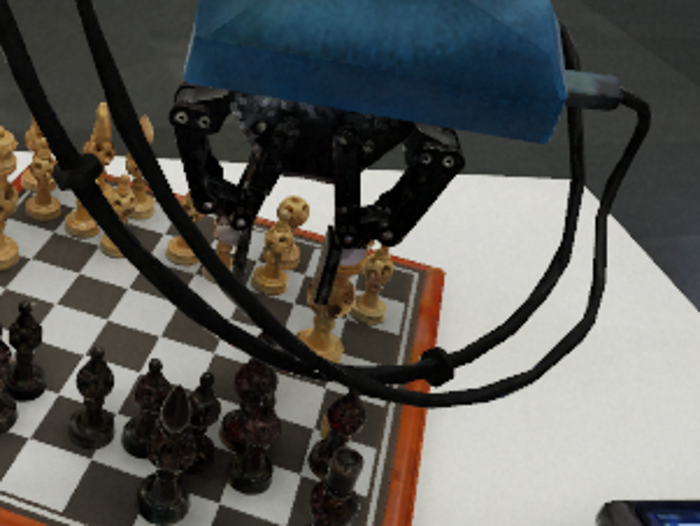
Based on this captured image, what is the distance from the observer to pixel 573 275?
0.78m

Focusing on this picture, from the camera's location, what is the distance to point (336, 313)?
553 millimetres

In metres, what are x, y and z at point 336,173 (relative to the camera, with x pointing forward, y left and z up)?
(0.390, 0.008, 0.041)

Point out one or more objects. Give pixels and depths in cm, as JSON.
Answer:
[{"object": "black pawn", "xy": [91, 375], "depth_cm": 45.0}, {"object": "black bishop", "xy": [166, 494], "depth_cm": 44.4}]

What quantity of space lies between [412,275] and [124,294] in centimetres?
23.4

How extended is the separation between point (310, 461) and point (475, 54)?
11.79 inches

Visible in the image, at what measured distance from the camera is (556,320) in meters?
0.72

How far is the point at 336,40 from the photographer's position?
26.9cm

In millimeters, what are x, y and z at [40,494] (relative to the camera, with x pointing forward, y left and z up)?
(441, 169, -127)

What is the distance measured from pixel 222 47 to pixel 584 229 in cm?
64.7

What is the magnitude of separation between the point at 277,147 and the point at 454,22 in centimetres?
12.7

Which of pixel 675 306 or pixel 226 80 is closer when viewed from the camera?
pixel 226 80

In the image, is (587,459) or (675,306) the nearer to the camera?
(587,459)

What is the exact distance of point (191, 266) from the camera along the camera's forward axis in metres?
0.64

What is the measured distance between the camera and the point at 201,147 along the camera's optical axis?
15.30 inches

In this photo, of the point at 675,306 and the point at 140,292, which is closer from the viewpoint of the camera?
the point at 140,292

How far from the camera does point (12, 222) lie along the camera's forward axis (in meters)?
0.63

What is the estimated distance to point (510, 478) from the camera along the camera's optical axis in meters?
0.57
